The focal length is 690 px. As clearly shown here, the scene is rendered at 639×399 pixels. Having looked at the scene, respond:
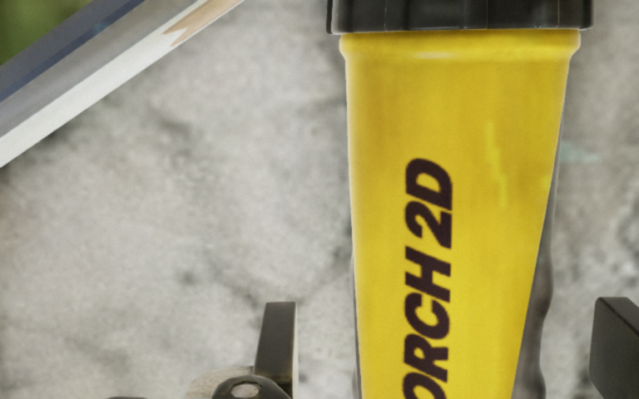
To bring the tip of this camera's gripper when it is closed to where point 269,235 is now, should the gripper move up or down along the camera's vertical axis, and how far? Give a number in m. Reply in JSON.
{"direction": "up", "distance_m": 0.021}

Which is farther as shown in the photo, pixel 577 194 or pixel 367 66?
pixel 577 194

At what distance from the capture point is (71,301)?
0.615 ft

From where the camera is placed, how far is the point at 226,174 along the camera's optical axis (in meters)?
0.179

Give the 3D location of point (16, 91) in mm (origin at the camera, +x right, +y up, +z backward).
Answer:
(-26, 9, -60)

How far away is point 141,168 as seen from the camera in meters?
0.178

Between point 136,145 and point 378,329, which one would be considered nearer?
point 378,329

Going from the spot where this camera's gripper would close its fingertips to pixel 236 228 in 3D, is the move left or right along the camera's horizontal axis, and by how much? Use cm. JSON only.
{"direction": "left", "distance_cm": 5.0}

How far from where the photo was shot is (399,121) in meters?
0.131

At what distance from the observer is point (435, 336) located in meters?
0.138

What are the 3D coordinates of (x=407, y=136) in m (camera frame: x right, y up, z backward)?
(0.017, 0.012, -0.131)

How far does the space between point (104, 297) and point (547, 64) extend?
5.00 inches

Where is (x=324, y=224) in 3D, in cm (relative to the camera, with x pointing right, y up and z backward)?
(0.1, -0.7, -18.3)

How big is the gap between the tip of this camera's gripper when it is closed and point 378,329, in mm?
29

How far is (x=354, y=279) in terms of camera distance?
0.502ft

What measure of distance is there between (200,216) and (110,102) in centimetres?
3.7

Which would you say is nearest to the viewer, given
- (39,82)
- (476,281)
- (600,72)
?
(39,82)

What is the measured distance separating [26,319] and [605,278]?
6.20 inches

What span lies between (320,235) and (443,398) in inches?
2.33

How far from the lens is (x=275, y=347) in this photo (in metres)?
0.135

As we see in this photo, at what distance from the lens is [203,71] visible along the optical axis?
0.566 feet

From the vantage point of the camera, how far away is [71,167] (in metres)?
0.178

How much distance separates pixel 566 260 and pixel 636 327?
47 mm

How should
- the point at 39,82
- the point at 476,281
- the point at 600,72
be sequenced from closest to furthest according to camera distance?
the point at 39,82, the point at 476,281, the point at 600,72

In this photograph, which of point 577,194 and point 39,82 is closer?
point 39,82

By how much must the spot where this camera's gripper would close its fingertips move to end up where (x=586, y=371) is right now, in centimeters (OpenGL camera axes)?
(4.7, -1.8, -2.8)

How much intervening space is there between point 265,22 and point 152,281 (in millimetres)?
74
